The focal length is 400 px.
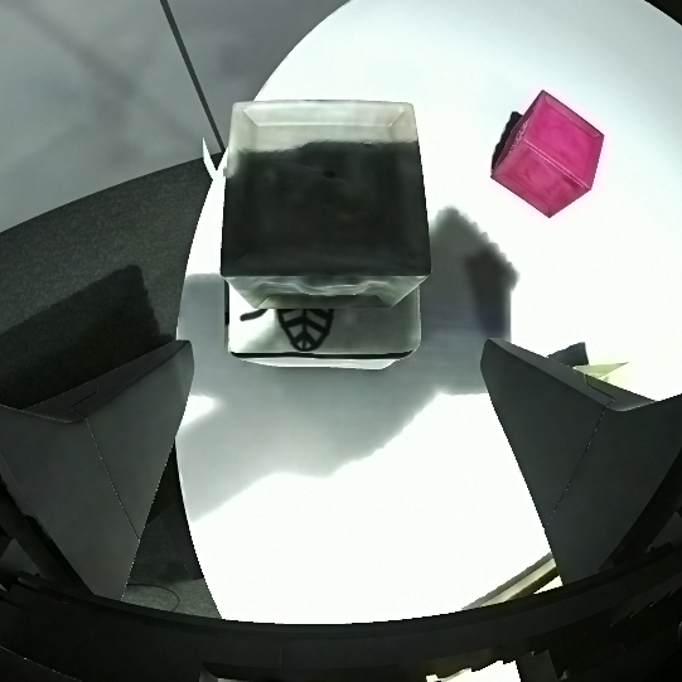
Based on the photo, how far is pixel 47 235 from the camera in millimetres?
935

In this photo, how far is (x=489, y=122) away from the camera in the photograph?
249mm

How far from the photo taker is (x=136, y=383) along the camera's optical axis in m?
0.076

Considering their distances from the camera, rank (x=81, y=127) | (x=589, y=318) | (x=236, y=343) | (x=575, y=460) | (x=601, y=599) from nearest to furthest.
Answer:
(x=601, y=599) → (x=575, y=460) → (x=236, y=343) → (x=589, y=318) → (x=81, y=127)

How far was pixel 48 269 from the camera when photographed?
3.048 feet

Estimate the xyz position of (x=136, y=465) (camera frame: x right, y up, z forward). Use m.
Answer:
(-0.044, -0.028, 0.076)

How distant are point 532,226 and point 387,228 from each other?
19.3cm

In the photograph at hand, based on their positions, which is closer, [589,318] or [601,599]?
[601,599]

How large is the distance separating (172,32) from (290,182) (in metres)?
0.728

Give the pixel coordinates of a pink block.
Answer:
[561, 163]

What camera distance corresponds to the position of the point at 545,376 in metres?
0.084

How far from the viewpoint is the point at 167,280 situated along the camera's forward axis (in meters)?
0.955

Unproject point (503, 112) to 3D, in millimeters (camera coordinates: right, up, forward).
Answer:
(129, 171, 251)

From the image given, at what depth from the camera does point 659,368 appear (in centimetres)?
24.5

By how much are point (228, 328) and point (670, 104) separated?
0.496 metres

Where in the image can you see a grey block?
[324,185]

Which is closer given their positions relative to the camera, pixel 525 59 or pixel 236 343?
pixel 236 343

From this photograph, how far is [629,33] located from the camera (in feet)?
0.916

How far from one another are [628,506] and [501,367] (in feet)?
0.174
